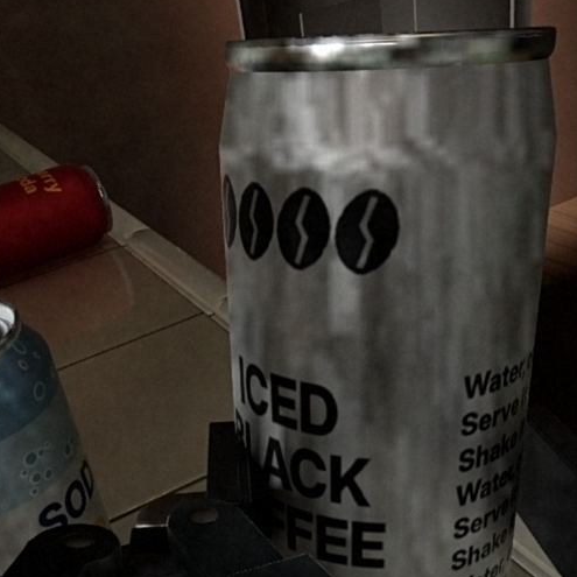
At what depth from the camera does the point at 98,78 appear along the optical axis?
1.934m

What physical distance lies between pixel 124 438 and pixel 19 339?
157 millimetres

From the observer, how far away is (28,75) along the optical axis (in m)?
1.850

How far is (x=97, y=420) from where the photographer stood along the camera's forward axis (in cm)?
42.0

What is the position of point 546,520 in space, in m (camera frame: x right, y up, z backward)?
(0.048, -0.044, -0.148)

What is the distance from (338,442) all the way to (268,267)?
0.102ft

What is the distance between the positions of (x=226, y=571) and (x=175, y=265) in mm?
481

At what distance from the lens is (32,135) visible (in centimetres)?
189.2

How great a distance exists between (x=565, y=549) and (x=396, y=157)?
7.6 cm

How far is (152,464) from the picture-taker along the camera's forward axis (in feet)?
1.244

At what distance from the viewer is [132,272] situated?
1.936ft

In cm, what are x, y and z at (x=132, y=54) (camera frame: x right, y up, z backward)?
(-37.0, 54.3, -195.9)

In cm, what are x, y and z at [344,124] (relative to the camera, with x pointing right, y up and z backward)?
(0.8, 2.3, -11.8)

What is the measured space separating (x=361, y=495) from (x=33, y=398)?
0.151m

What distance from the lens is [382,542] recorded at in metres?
0.135

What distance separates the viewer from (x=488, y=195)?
0.399 ft

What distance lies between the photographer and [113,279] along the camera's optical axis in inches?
22.97
